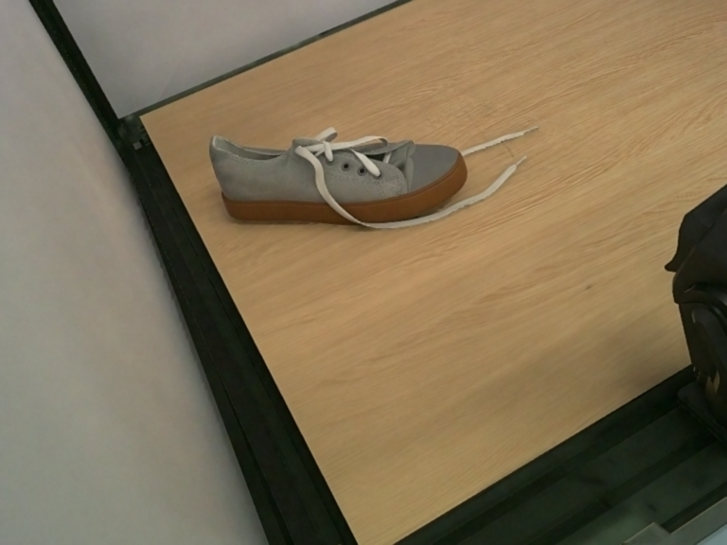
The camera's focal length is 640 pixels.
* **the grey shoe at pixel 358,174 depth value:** 24 inches
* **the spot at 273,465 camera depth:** 19 inches
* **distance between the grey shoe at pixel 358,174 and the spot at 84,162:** 10 inches
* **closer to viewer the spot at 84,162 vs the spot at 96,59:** the spot at 84,162
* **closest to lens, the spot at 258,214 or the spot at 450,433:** the spot at 450,433
